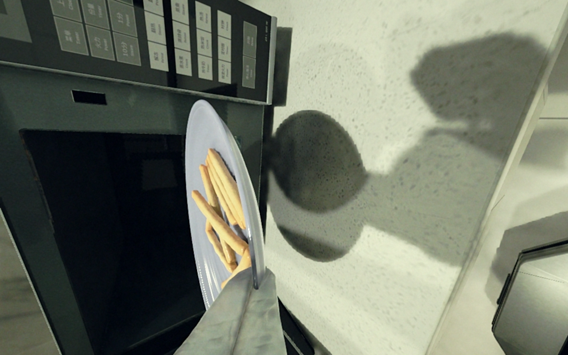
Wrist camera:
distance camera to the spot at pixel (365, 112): 168 mm.
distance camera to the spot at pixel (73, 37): 137 mm.
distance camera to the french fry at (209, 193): 155 mm.
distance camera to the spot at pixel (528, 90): 95 mm.
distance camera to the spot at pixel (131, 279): 373 mm.
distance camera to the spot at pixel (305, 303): 277 mm.
